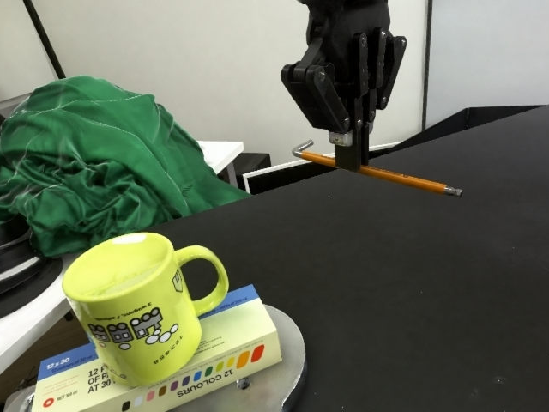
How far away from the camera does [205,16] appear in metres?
1.54

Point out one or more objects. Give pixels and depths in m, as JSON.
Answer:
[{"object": "orange hex key", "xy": [375, 172], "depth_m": 0.308}, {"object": "yellow green mug", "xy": [151, 299], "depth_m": 0.286}]

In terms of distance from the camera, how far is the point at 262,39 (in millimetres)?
1507

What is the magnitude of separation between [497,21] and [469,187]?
886 millimetres

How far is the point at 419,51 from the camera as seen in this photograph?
4.370ft

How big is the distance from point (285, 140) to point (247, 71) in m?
0.32

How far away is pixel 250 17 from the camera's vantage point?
4.858 ft

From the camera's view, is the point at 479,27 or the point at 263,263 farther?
the point at 479,27

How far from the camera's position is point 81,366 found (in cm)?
34.4

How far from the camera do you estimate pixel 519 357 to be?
1.170 ft

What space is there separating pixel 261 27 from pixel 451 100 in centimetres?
76.2

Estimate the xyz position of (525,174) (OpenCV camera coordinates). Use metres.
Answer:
(0.427, -0.053, 0.643)

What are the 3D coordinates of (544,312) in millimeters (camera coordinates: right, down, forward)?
(283, 111, 397)

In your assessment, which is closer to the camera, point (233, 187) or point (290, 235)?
point (290, 235)

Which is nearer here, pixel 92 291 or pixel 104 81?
pixel 92 291

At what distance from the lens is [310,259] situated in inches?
20.81

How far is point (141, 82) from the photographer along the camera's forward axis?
71.10 inches

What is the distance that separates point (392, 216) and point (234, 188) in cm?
39.0
